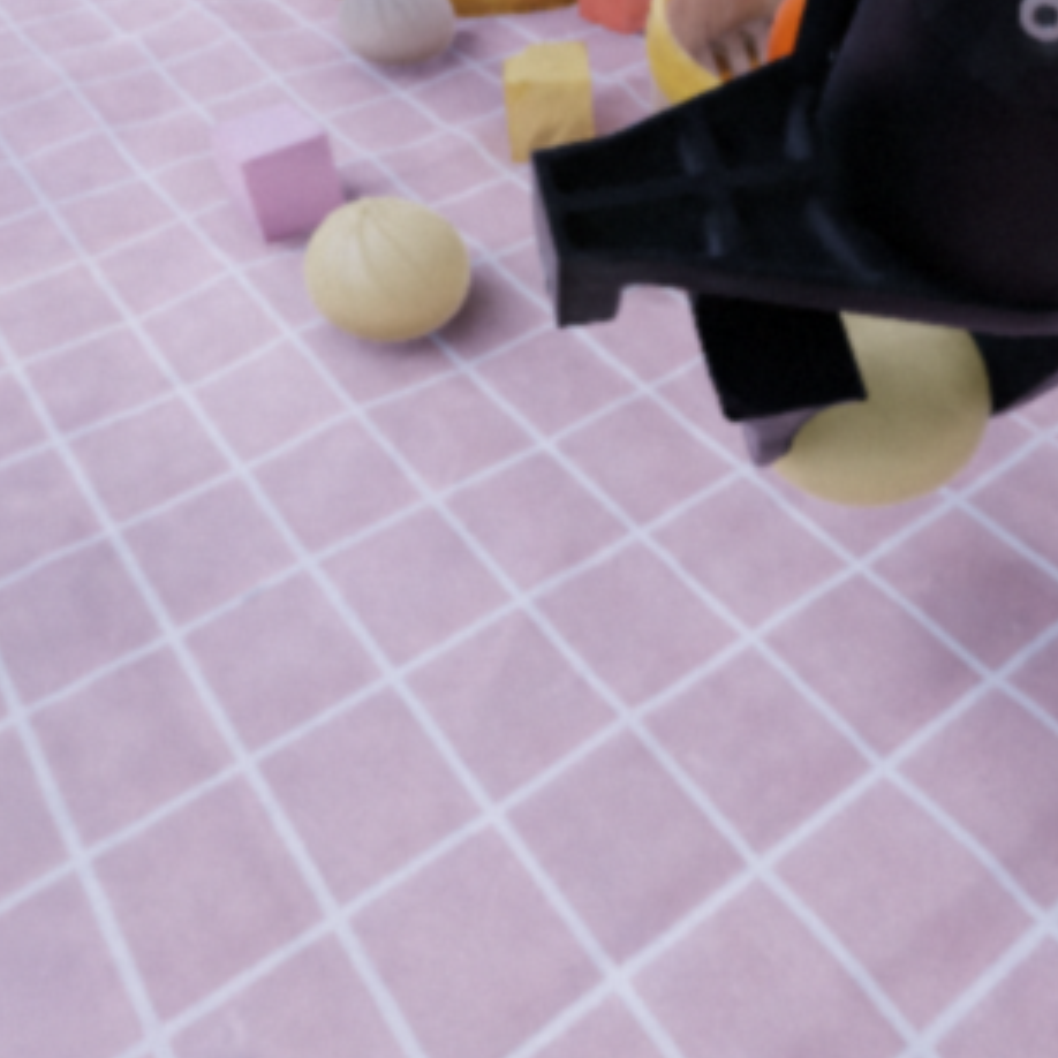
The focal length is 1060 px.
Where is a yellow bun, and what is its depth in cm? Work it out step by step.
Pixel: (350, 264)
Edge pixels: (304, 269), (469, 269)
Apparent size = 469 - 304 = 165 px
Real size ≈ 5.3 cm
Depth = focal length * real size / apparent size = 1060 * 5.3 / 165 = 34.0 cm
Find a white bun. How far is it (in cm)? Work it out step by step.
Pixel: (406, 15)
Edge pixels: (338, 13), (452, 13)
Apparent size = 452 - 338 = 114 px
Real size ≈ 5.2 cm
Depth = focal length * real size / apparent size = 1060 * 5.2 / 114 = 48.4 cm
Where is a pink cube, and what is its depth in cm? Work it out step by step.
Pixel: (288, 171)
Edge pixels: (258, 110), (300, 234)
Apparent size = sqrt((300 - 258)^2 + (234 - 110)^2) = 131 px
Real size ≈ 4.8 cm
Depth = focal length * real size / apparent size = 1060 * 4.8 / 131 = 38.8 cm
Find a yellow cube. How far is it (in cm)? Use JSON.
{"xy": [558, 108], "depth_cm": 42.2}
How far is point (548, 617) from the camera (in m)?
0.280
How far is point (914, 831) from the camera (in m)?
0.237
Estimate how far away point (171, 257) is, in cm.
39.4
